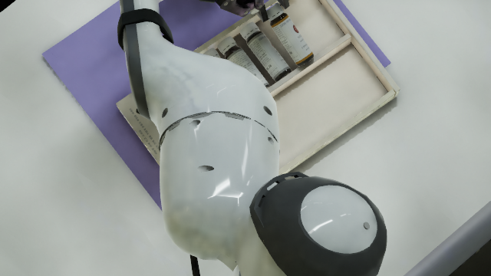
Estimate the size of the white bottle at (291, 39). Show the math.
Real size ≈ 6.4 cm
Edge pixels: (277, 17), (306, 61)
Size in pixels = √((306 - 277)² + (61 - 17)²) = 53 px
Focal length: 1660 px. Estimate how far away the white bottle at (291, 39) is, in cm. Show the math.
Distance from the camera = focal length × real size / size in pixels = 1660 × 6.4 / 53 = 200.5 cm
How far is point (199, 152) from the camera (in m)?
1.461
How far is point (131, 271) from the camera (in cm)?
194.7
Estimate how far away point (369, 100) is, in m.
1.995
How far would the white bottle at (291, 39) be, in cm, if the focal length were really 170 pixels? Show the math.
Distance from the camera = focal length × real size / size in pixels = 170 × 6.4 / 53 = 20.5 cm
